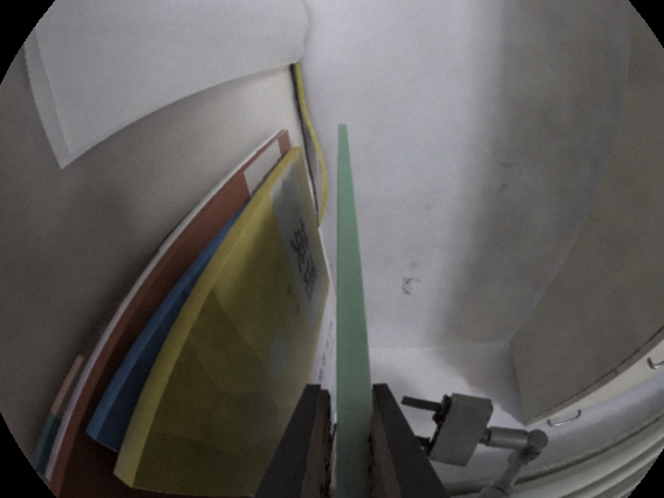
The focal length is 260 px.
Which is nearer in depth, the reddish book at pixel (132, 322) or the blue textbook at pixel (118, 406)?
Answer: the blue textbook
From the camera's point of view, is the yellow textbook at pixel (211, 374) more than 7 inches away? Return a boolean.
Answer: false
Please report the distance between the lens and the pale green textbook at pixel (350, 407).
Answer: approx. 2.0 inches
